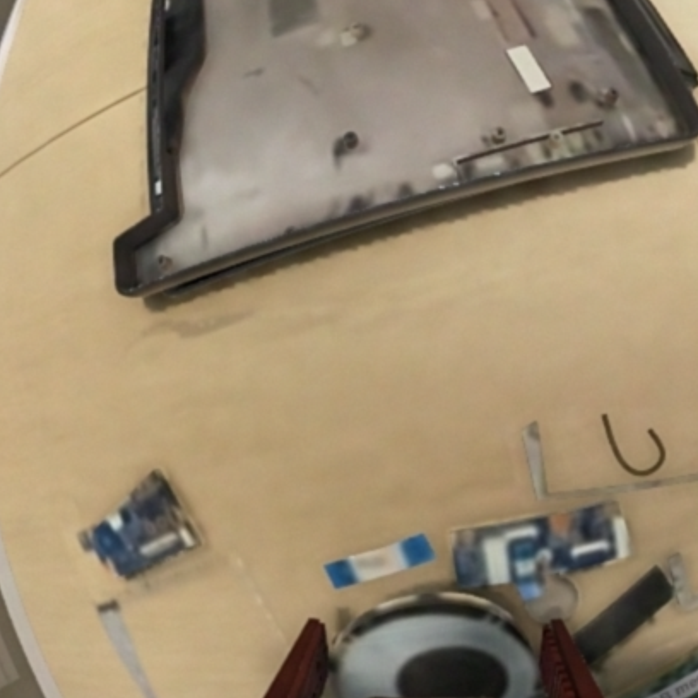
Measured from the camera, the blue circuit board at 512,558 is 152 millimetres away.
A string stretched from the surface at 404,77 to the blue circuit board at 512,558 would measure 190 millimetres.
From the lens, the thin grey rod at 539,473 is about 154 millimetres away.
